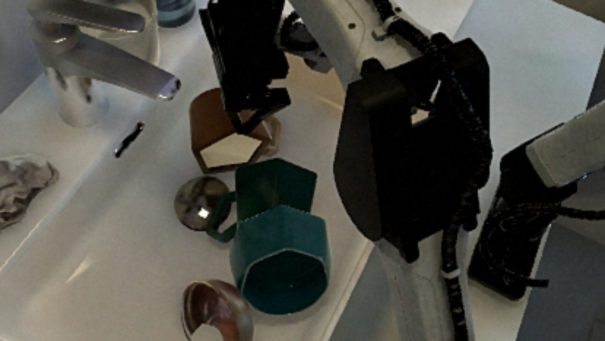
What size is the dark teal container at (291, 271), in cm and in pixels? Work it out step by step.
Real size ≈ 11.6 cm
Opposite edges: (279, 204), (279, 315)
Size in the image = 315 − 204 = 111 px
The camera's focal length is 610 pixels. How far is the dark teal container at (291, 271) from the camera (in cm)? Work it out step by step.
Distance = focal length × real size ÷ size in the image = 610 × 11.6 ÷ 111 = 63.7 cm
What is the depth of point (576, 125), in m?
0.585
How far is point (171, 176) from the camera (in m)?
0.741
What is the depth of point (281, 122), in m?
0.801
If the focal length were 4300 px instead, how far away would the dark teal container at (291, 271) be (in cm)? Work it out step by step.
Distance = focal length × real size ÷ size in the image = 4300 × 11.6 ÷ 111 = 449.4 cm
